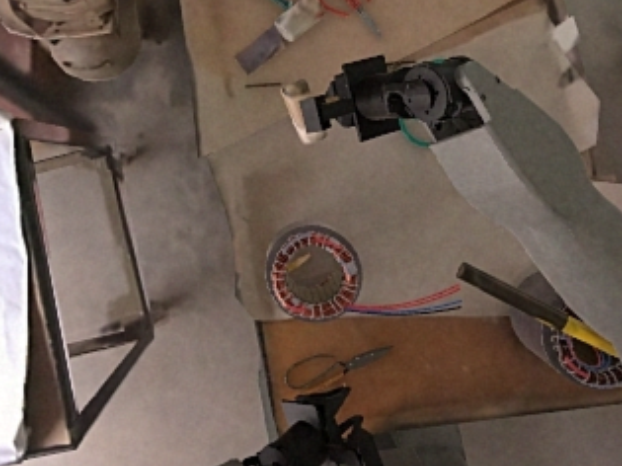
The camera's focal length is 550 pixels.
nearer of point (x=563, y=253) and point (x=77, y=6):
point (x=563, y=253)
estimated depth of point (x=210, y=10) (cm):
96.1
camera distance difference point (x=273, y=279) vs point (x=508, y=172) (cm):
27.1
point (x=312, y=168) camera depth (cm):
101.0
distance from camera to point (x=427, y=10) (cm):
99.0
